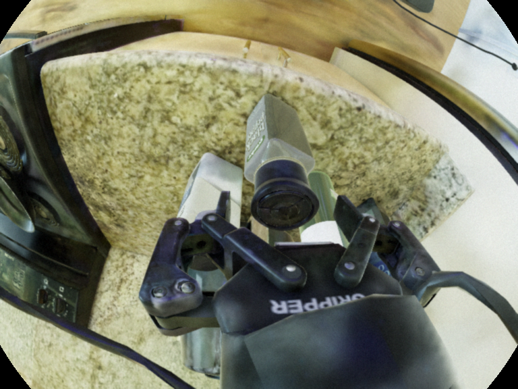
With the gripper as reference, the pepper container seen at (268, 157) sits to the left.
In end-effector coordinates, the vertical delta from the gripper's pointing axis to the pepper container seen at (268, 157) is 2.9 cm up.
From the hand's current position, the spot at pixel (143, 194) is to the left.
